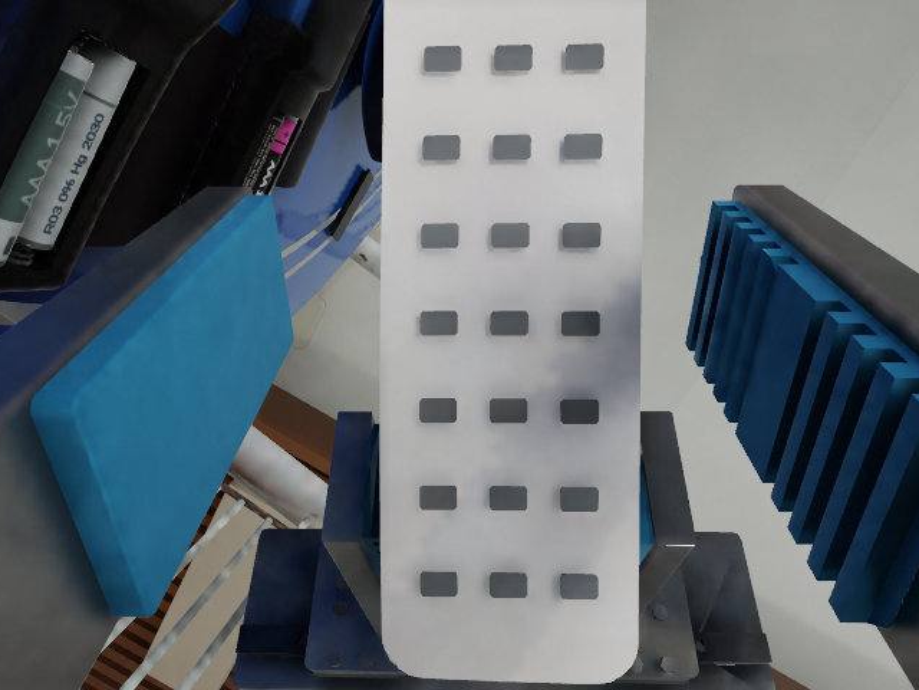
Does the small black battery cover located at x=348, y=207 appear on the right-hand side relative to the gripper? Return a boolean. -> false
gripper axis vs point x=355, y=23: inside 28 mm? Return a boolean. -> false
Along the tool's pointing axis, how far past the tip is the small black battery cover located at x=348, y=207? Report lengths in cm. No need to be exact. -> 30
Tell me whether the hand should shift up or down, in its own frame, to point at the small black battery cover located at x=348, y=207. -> down
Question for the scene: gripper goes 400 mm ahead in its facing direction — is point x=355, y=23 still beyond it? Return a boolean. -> false
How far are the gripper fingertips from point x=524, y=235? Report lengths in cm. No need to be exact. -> 1
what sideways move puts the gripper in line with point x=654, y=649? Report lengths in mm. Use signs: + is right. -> 45
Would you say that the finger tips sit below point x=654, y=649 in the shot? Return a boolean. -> false
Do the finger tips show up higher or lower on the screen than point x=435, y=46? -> lower
